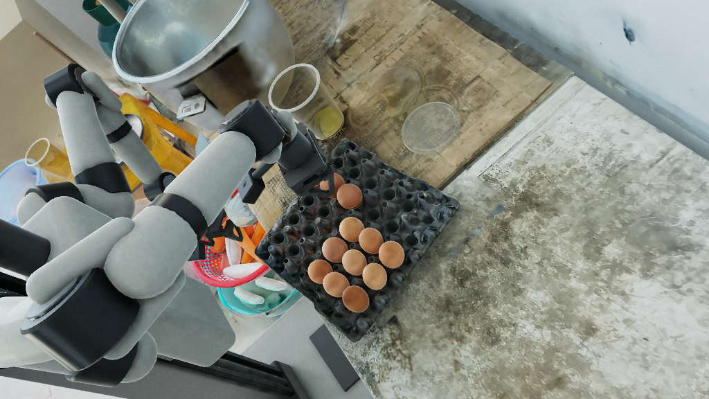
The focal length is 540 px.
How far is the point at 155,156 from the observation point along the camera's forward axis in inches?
73.06

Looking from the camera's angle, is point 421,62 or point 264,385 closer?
point 421,62

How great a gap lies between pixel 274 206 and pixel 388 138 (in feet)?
0.867

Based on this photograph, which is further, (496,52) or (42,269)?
(496,52)

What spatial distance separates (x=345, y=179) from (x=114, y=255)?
1.765 ft

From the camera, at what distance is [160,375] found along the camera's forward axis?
1.057 m

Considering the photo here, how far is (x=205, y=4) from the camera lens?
3.904 feet

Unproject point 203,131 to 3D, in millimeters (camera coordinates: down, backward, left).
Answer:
(-158, -1279, 355)

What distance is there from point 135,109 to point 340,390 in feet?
4.057

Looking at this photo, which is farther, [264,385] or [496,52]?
[264,385]

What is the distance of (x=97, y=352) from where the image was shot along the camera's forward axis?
0.494 metres

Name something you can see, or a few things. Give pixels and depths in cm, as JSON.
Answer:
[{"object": "clear flat lid", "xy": [429, 120], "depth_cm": 102.0}, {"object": "clear plastic cup", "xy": [41, 150], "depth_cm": 194.6}, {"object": "egg", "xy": [368, 237], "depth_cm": 86.6}]

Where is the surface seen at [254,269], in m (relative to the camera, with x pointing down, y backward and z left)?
(0.219, -1.712, 0.314)

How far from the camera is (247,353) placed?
1.664 m

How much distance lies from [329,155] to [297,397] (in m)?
0.741

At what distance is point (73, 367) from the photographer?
1.641 feet

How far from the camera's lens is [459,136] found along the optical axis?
3.216 ft

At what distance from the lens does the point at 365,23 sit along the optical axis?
121.1cm
